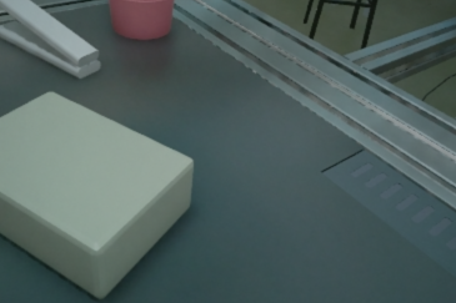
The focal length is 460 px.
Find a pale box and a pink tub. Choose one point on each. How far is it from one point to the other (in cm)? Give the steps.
Pale box: pixel (96, 206), depth ≈ 19.6 cm
Pink tub: pixel (140, 18), depth ≈ 38.6 cm
Difference across the image ≈ 12.6 cm
Depth difference = 38.6 − 19.6 = 19.0 cm
Total distance = √(difference across the image² + depth difference²) = √(12.6² + 19.0²) = 22.8 cm
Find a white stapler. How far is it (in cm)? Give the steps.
Position in the image: (55, 49)
Opposite edges: (27, 51), (52, 17)
Size in pixels = √((52 − 27)² + (51 − 17)²) = 42 px
Physical size ≈ 3.4 cm
Distance = focal length × physical size / size in pixels = 460 × 3.4 / 42 = 37.2 cm
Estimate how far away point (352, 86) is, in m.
0.370
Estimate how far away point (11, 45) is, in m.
0.370
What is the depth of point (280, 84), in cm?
36.2
